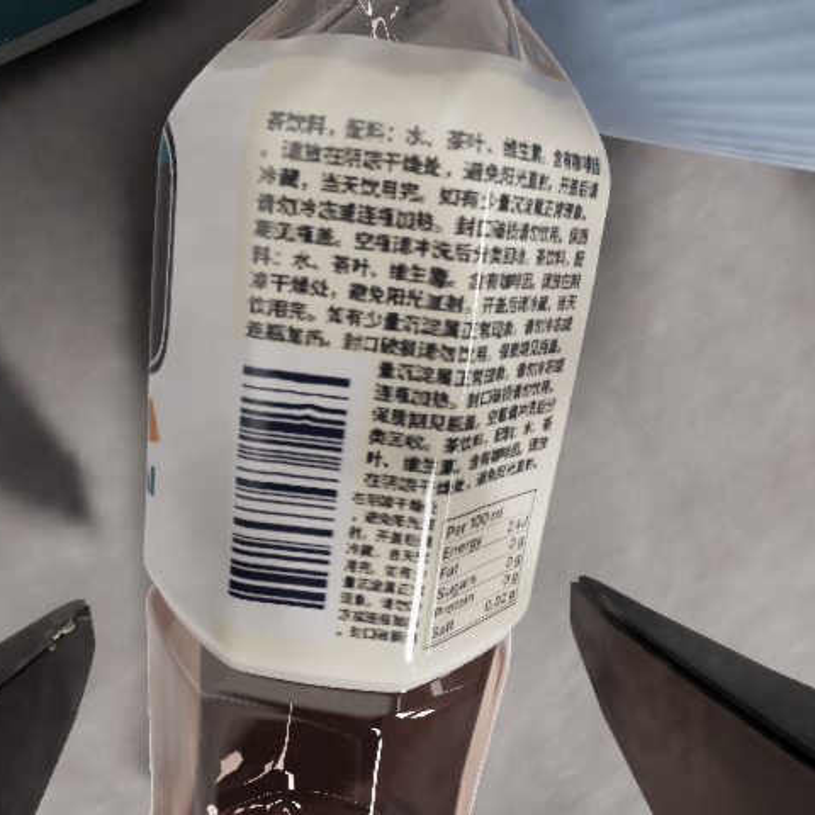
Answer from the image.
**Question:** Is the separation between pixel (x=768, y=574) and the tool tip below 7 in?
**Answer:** yes

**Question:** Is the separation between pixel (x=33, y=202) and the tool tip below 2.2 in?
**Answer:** no

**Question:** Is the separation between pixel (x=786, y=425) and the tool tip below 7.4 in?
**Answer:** yes

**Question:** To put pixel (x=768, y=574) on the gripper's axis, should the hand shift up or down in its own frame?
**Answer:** down

